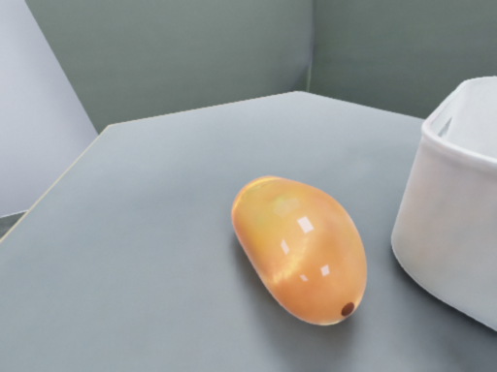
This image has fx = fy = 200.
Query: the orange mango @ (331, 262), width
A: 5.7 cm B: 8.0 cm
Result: A: 5.7 cm
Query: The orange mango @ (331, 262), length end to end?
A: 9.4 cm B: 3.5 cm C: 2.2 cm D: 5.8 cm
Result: A: 9.4 cm
